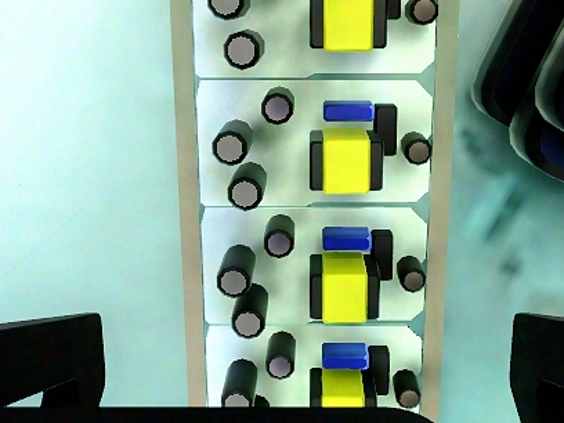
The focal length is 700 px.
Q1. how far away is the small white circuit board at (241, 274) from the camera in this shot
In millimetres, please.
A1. I'd say 155 millimetres.

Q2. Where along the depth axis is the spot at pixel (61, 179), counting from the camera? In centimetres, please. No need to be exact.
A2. The depth is 17 centimetres.

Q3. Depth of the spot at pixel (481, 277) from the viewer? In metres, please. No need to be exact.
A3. Estimated at 0.17 metres.

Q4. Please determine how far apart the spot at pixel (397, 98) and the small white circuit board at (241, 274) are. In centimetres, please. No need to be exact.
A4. It's about 5 centimetres.

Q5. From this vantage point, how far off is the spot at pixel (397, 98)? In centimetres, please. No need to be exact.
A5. That's 16 centimetres.

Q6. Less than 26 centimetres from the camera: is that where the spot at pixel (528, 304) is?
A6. yes

